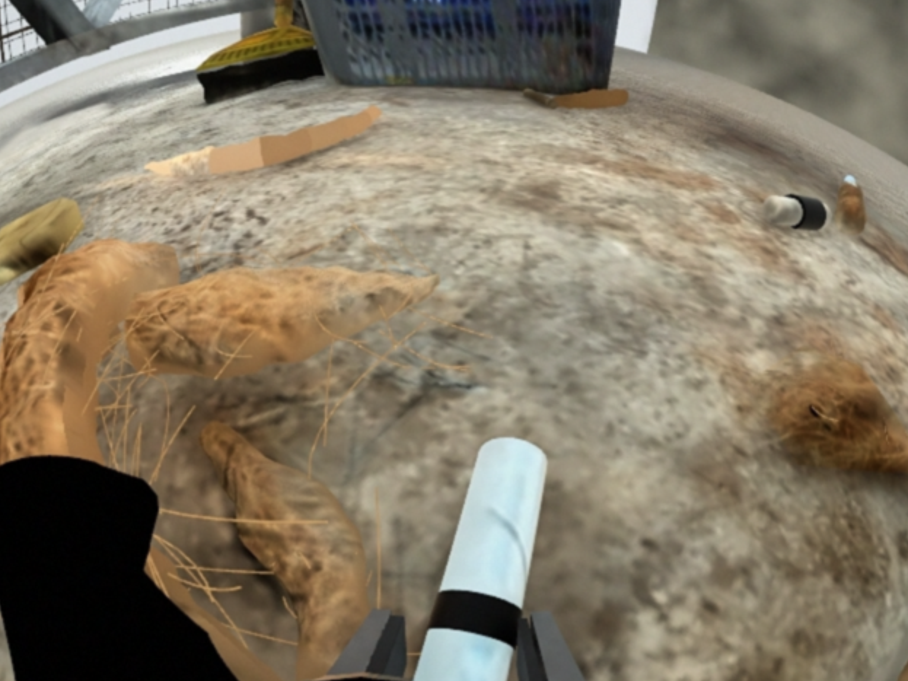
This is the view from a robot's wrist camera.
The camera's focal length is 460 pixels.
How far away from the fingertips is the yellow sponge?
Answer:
The separation between the fingertips and the yellow sponge measures 0.316 metres.
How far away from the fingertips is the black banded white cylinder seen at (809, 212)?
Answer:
The separation between the fingertips and the black banded white cylinder seen at (809, 212) measures 0.403 metres.
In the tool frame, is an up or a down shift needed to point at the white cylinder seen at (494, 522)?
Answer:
To aim directly at the white cylinder seen at (494, 522), the end effector must shift, in its own frame, up.
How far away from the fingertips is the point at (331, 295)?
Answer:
The separation between the fingertips and the point at (331, 295) measures 0.110 metres.
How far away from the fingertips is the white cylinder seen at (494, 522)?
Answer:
The separation between the fingertips and the white cylinder seen at (494, 522) measures 0.028 metres.
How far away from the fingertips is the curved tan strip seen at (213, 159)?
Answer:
The separation between the fingertips and the curved tan strip seen at (213, 159) measures 0.336 metres.
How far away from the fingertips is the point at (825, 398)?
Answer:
The separation between the fingertips and the point at (825, 398) measures 0.162 metres.
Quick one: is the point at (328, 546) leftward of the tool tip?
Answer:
yes
